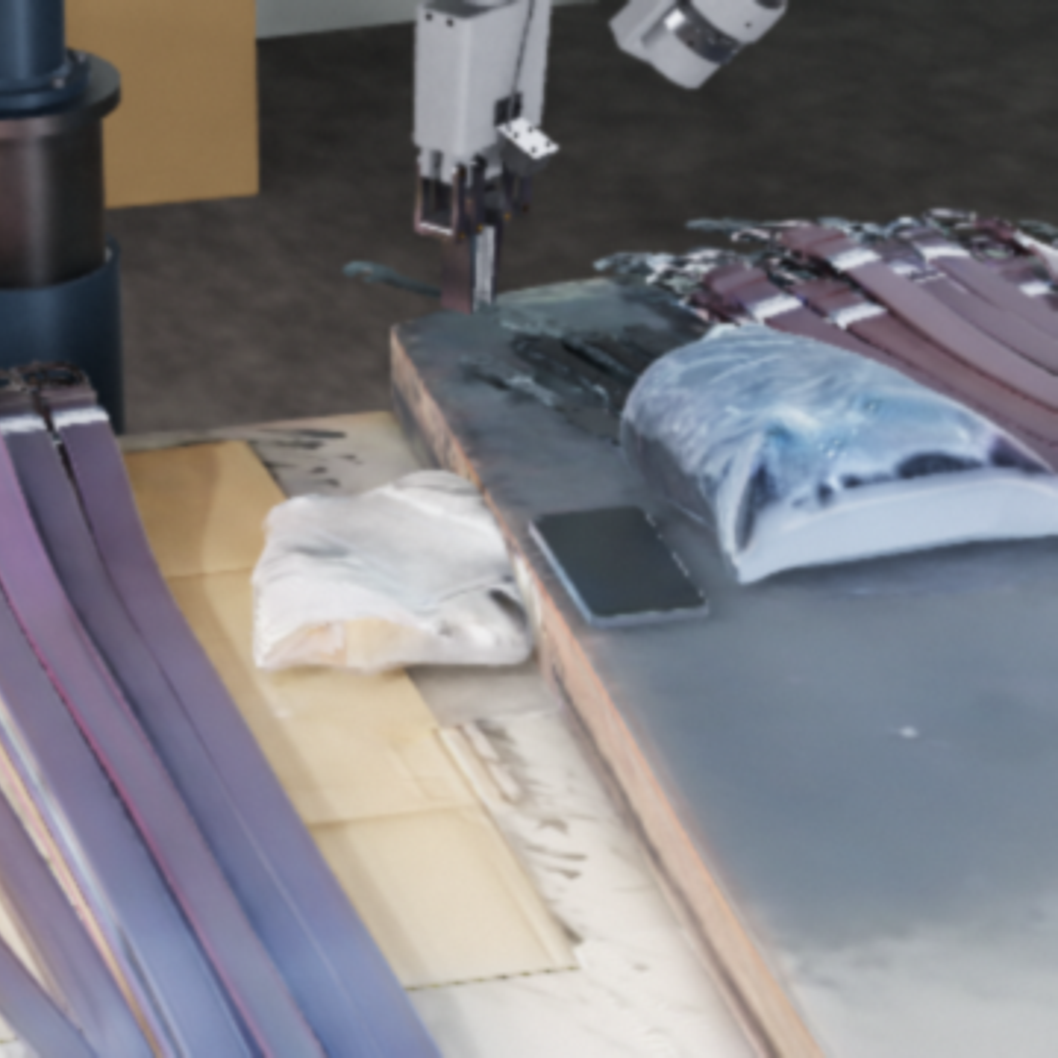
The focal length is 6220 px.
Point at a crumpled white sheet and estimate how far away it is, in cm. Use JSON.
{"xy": [451, 562], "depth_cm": 395.1}
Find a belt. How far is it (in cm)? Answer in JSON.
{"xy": [13, 977], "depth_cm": 352.9}
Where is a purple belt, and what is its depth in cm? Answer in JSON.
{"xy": [19, 577], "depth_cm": 392.5}
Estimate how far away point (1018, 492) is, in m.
3.889
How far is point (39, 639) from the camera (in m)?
3.857
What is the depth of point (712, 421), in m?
3.920
